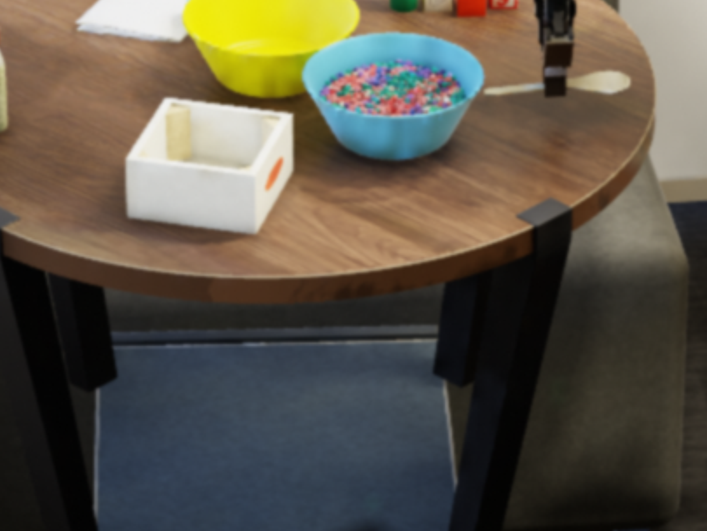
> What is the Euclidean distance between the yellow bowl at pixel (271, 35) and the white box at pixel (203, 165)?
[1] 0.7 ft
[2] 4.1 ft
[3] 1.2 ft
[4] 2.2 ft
3
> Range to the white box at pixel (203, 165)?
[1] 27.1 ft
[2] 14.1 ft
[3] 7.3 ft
2
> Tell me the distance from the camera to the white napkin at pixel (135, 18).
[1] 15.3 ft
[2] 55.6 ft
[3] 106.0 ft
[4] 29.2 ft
1
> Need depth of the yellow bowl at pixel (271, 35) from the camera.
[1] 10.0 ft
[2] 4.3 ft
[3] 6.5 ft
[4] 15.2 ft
4
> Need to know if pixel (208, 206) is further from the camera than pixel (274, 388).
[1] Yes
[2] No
2
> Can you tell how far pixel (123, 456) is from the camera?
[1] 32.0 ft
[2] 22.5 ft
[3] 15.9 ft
3
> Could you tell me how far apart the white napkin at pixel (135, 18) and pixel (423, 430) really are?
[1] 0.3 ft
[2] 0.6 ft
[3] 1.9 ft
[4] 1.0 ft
3
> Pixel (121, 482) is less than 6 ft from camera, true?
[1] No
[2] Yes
1
